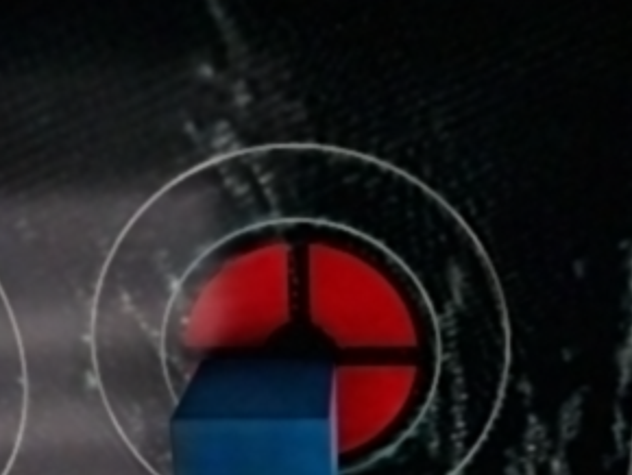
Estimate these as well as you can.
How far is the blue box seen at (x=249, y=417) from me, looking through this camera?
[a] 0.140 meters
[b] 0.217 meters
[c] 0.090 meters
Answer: a
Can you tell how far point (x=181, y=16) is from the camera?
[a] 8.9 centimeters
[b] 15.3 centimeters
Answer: b
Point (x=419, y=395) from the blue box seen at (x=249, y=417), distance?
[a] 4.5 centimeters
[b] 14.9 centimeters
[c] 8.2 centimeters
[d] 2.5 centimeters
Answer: a
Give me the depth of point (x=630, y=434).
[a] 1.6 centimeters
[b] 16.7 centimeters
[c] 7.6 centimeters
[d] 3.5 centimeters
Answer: b
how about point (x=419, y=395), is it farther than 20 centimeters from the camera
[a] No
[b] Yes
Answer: a
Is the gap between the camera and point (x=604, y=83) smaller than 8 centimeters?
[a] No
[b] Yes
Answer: a
